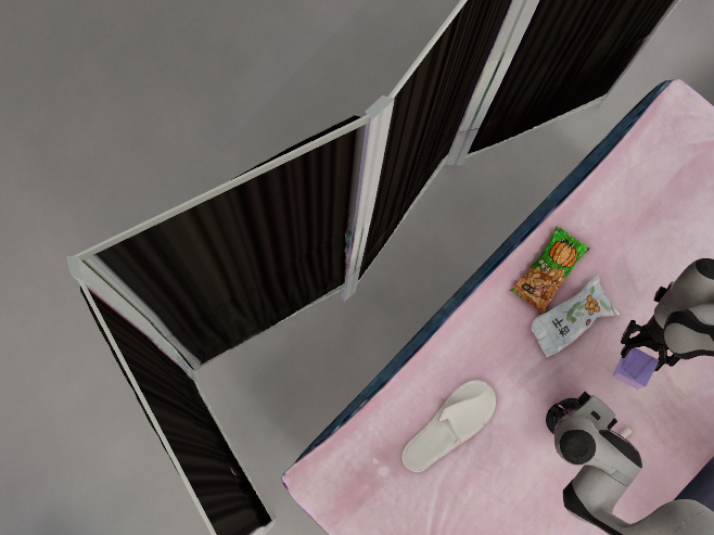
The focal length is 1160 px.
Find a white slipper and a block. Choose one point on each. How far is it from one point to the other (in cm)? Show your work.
White slipper: pixel (468, 415), depth ≈ 273.6 cm
Block: pixel (642, 365), depth ≈ 259.9 cm
Gap across the image ≈ 39.0 cm
Depth gap = 273.6 - 259.9 = 13.7 cm
Straight-line distance = √(gap across the image² + depth gap²) = √(39.0² + 13.7²) = 41.3 cm
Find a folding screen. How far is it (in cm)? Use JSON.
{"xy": [193, 302], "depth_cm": 253.0}
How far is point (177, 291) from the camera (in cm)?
235.9
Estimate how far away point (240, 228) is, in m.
2.13
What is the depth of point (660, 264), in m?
2.78
